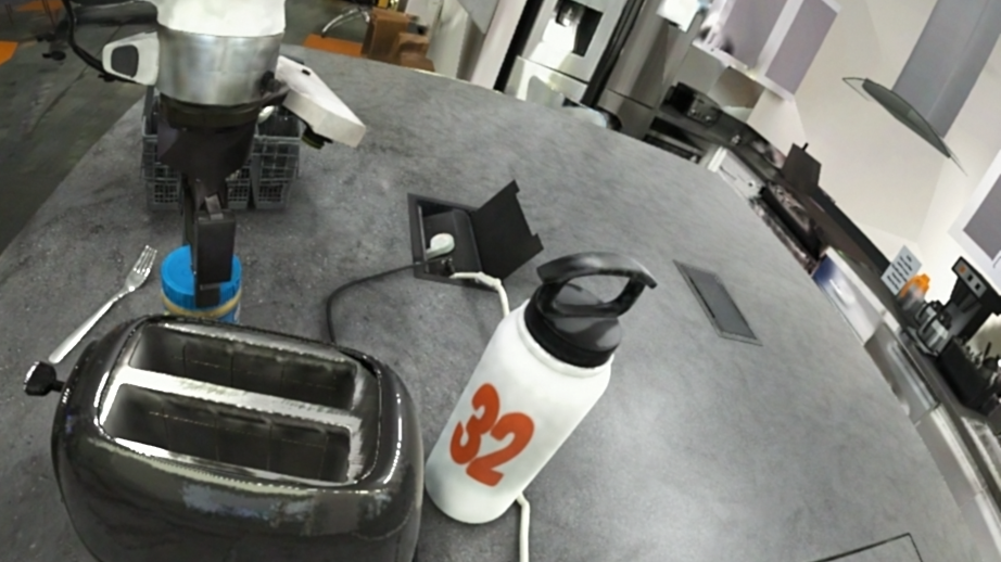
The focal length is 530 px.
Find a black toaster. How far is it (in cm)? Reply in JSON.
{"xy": [175, 437], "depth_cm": 30.6}
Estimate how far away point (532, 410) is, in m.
0.352
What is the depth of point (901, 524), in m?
0.651
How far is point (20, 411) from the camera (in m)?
0.384
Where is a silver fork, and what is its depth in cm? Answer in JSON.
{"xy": [135, 280], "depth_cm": 54.1}
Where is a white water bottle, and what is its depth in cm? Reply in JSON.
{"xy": [554, 396], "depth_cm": 34.0}
